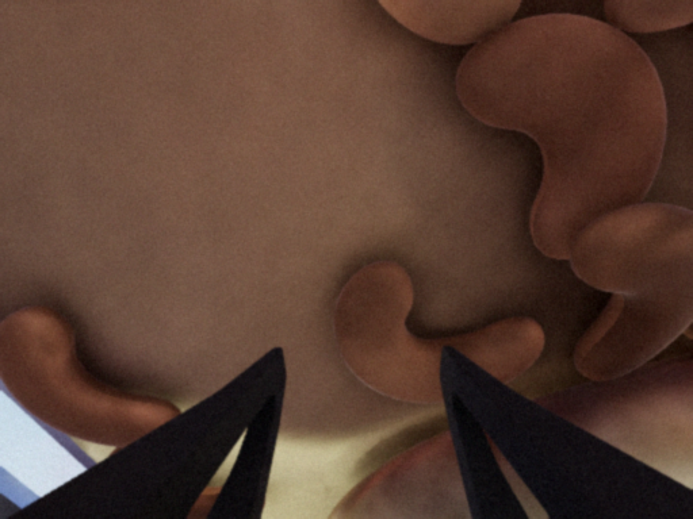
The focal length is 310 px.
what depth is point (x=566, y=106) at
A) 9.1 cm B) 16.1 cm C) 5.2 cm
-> A
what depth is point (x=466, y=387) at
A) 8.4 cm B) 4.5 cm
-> A
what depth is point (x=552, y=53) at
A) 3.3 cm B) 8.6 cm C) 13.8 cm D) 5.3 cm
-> B
